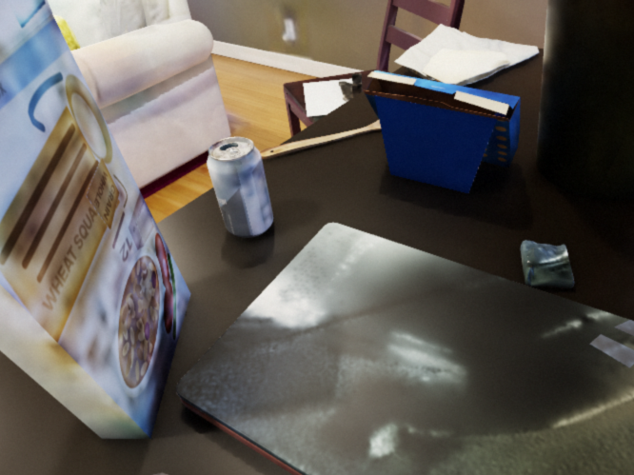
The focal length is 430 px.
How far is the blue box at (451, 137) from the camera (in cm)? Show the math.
Real size ≈ 19.5 cm
Endpoints: (380, 124), (516, 149)
Size in the image = √((516 − 380)² + (149 − 124)²) = 138 px
Depth = focal length × real size / size in the image = 430 × 19.5 / 138 = 60.8 cm
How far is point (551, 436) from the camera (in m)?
0.34
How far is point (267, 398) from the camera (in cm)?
37.8
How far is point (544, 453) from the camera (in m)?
0.33
